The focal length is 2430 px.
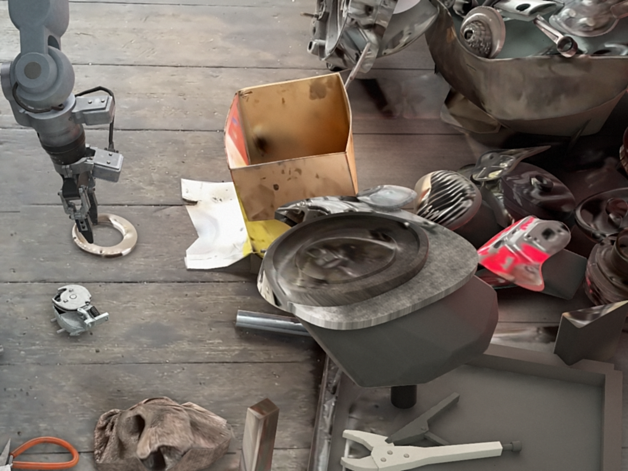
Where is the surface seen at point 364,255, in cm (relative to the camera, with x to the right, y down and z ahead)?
(7.1, 2.8, 344.8)

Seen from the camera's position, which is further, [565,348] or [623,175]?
[623,175]

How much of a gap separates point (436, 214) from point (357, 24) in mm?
411

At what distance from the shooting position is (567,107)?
403.5 cm

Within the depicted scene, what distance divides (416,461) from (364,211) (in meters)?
0.37

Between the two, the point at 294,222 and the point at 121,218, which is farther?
the point at 121,218

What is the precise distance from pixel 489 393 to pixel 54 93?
800 mm

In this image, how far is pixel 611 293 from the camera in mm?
3819

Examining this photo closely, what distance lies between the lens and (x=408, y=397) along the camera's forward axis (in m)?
3.62

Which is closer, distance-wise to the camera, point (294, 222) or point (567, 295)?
point (294, 222)

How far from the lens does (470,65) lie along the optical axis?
399.9 centimetres

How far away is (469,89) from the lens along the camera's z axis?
13.291 feet

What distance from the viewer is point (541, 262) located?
379.0cm

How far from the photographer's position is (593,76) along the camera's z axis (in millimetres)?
4020

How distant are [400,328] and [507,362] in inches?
14.14

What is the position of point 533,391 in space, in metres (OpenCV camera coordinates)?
(0.335, 0.238, 3.713)

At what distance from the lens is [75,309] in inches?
144.19
